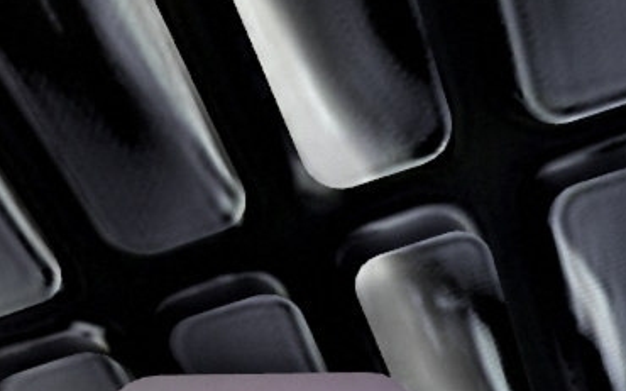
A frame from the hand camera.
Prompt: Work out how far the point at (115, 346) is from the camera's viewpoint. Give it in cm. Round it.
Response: approx. 12 cm

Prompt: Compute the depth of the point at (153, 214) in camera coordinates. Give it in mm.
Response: approx. 107 mm

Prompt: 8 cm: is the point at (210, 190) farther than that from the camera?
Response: yes

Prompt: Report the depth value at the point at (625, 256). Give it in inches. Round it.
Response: approx. 4 in

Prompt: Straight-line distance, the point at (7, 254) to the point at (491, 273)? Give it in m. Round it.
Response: approx. 0.07 m

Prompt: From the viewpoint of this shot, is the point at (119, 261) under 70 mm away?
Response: no

